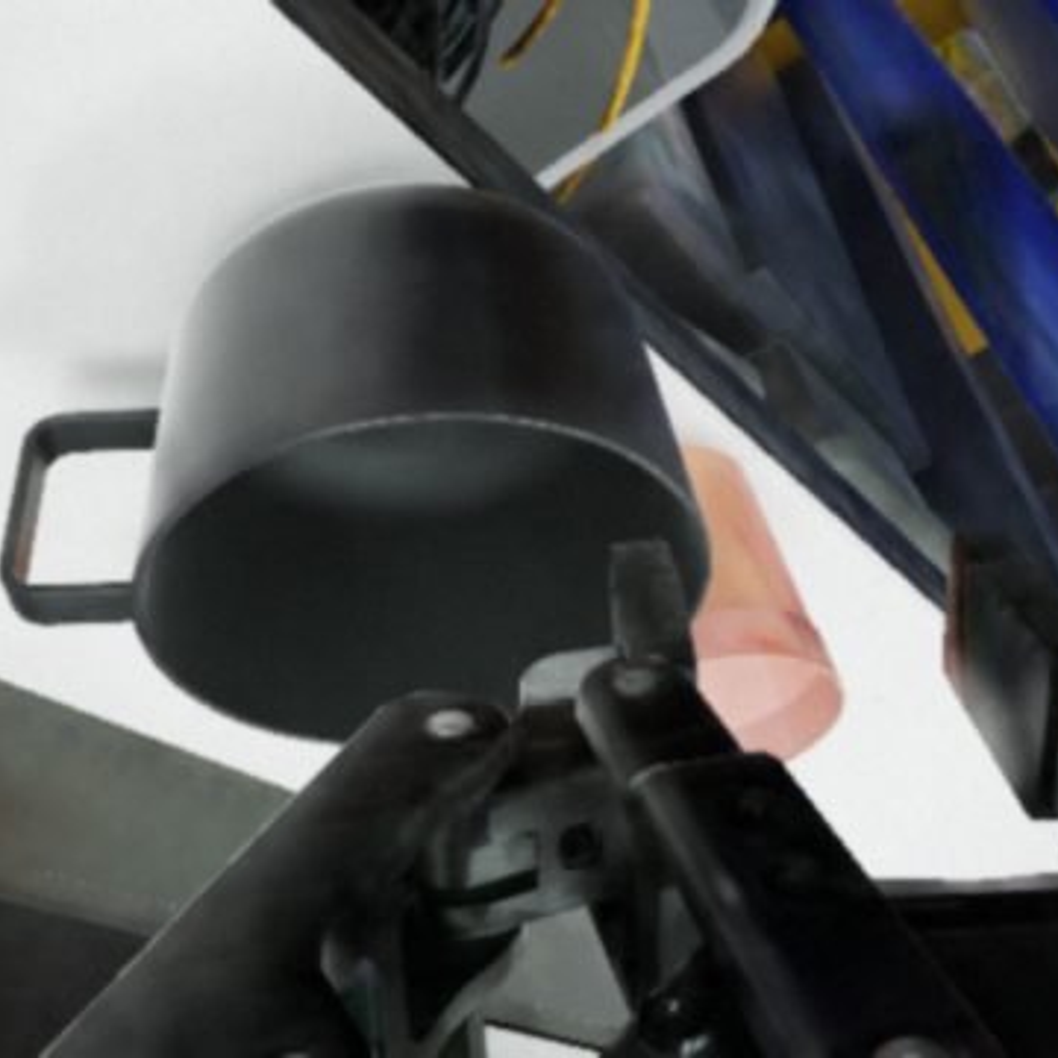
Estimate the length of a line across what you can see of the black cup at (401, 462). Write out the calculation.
True size ≈ 14.5 cm
Opposite edges: (5, 594), (654, 378)
Size in the image = sqrt((654 - 5)^2 + (594 - 378)^2) = 684 px
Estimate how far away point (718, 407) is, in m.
0.374
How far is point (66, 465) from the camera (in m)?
0.354
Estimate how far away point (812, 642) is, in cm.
34.1
